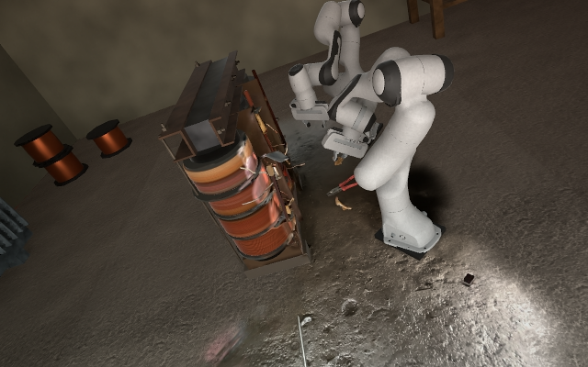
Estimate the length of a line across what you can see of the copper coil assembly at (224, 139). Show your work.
Real span ≈ 81.7 cm
Endpoints: (191, 74), (285, 259)
Span in pixels = √((285 − 191)² + (259 − 74)²) = 208 px
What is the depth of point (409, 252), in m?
1.28
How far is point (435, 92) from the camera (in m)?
0.95
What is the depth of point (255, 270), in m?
1.43
